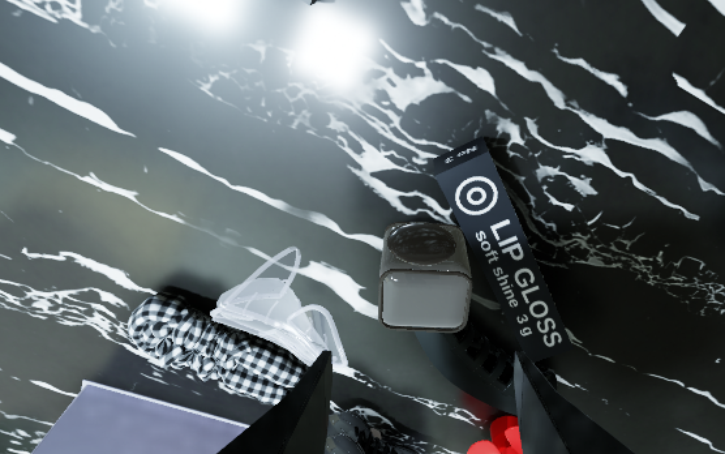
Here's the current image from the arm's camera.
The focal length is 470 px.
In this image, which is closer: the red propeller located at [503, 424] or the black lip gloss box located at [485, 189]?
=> black lip gloss box
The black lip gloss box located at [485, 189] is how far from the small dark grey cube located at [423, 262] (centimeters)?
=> 4.1
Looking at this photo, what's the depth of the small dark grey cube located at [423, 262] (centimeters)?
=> 19.0
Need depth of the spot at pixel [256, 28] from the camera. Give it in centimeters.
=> 19.3
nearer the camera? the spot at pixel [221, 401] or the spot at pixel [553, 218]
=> spot at pixel [553, 218]
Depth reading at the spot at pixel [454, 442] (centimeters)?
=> 30.0
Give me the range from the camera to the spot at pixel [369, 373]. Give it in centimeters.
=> 27.7
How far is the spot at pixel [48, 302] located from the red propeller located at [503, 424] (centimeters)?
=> 26.6
